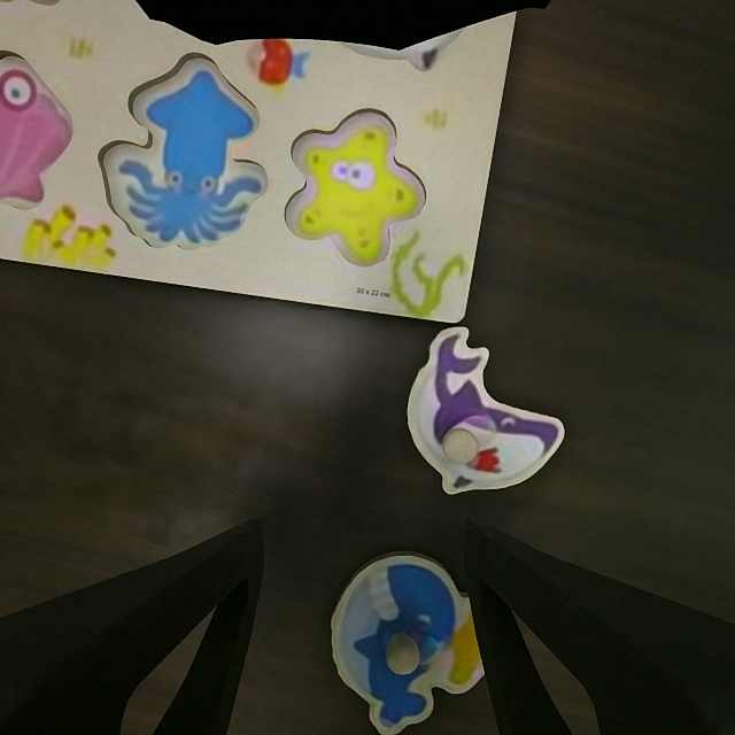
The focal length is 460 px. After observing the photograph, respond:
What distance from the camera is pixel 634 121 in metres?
0.165

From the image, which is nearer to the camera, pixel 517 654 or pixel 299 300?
pixel 517 654

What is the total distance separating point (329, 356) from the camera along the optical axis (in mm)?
172

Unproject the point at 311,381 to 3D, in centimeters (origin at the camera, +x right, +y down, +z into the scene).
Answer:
(-2.1, 0.5, 17.3)

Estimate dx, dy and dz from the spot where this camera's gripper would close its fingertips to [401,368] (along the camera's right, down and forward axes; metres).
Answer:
(0.014, -0.044, 0.058)

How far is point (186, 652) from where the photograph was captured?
0.185 meters

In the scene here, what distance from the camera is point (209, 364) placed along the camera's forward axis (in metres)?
0.172

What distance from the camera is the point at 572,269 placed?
17.0cm

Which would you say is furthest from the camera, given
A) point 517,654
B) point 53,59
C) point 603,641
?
point 53,59

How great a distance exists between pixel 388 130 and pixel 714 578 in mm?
217

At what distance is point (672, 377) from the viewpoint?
17.6 centimetres

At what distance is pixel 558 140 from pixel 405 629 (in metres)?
0.194

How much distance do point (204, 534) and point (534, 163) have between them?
0.614 feet

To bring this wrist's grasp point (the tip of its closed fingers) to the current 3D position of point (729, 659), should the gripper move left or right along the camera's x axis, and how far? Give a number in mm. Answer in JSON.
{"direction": "right", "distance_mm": 36}

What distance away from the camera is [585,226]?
0.169m

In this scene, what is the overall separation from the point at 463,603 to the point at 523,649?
0.318ft

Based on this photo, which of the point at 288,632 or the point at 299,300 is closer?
the point at 299,300

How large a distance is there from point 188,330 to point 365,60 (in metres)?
0.112

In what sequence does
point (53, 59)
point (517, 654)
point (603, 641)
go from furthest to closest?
point (53, 59), point (517, 654), point (603, 641)

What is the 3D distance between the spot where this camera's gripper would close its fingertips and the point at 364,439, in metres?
0.063

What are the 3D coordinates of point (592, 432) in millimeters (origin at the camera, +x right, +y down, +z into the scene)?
(87, 25, 178)

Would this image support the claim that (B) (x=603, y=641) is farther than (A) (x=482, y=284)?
No

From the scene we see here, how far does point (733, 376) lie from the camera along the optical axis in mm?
176

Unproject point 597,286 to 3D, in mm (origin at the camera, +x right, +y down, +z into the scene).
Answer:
(86, -30, 171)

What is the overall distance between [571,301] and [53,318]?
0.632ft

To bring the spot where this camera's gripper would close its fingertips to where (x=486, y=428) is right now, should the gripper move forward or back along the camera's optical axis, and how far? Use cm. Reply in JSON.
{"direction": "forward", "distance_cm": 5.8}

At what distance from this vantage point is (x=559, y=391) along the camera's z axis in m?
0.175
